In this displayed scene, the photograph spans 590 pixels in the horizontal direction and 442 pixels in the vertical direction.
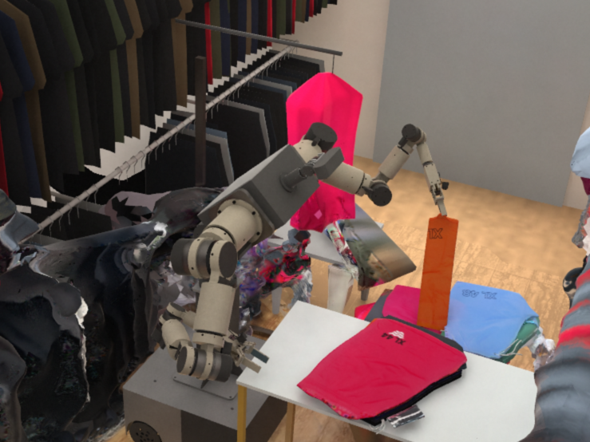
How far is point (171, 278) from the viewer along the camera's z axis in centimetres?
349.8

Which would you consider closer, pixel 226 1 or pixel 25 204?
pixel 25 204

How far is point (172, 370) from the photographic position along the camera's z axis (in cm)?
329.5

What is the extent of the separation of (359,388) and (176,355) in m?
0.545

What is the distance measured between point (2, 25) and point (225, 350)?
115.4 centimetres

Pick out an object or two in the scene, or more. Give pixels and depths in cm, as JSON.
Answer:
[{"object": "orange shorts", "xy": [440, 233], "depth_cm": 322.3}, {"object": "red shorts", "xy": [355, 370], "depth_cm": 259.3}]

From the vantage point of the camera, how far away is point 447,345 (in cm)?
271.9

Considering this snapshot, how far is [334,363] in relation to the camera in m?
2.619

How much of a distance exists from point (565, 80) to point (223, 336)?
3102 mm

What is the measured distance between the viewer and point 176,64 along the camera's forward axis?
11.180 feet

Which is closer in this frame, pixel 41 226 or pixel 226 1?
pixel 41 226

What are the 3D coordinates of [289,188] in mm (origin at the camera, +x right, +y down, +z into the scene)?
(-18, -103, 2750)

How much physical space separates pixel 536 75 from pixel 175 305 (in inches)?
119.27

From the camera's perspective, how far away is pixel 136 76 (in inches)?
124.86

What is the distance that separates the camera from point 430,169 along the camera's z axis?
3230 millimetres

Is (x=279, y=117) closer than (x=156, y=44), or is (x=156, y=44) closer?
(x=156, y=44)

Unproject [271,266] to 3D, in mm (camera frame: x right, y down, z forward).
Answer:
(-105, 204, 3908)

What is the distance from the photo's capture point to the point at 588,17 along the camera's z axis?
458.6 centimetres
